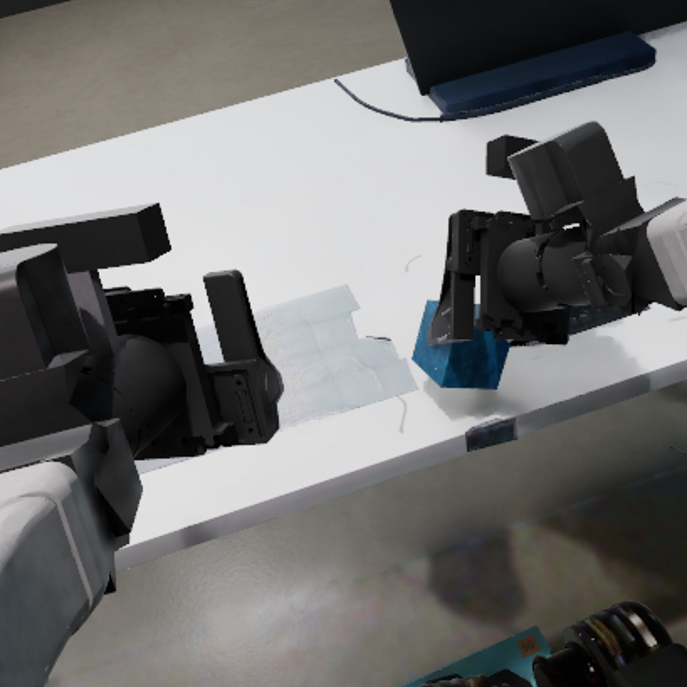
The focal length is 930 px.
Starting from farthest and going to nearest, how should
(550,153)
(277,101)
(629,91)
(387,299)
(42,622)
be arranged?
(277,101)
(629,91)
(387,299)
(550,153)
(42,622)

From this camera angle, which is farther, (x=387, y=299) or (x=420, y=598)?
(x=420, y=598)

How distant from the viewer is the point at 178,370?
20.13 inches

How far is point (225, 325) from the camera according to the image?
1.718 ft

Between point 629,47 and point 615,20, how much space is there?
5.2cm

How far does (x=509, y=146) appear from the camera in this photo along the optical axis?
687 mm

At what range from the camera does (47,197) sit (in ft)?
4.15

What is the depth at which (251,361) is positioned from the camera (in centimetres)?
52.2

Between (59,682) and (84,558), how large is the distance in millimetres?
1387

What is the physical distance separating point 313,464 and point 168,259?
0.39m

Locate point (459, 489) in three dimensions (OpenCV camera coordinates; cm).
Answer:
(21.8, 27.5, 173.8)

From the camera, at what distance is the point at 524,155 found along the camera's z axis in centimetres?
62.3

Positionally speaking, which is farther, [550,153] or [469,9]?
[469,9]

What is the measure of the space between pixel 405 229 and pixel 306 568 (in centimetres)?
80.9

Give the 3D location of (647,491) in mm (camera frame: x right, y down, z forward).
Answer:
(551, 268, 1661)

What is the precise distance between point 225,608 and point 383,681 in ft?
1.05

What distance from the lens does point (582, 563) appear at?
1.57m

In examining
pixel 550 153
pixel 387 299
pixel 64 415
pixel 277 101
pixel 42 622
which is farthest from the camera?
pixel 277 101

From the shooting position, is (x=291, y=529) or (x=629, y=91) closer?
(x=629, y=91)

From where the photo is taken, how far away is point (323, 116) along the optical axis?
1.31 metres

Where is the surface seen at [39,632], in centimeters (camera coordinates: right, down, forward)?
(-9.4, 9.0, 28.9)

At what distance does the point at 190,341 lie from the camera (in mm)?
508

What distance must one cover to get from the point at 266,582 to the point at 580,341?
956 mm
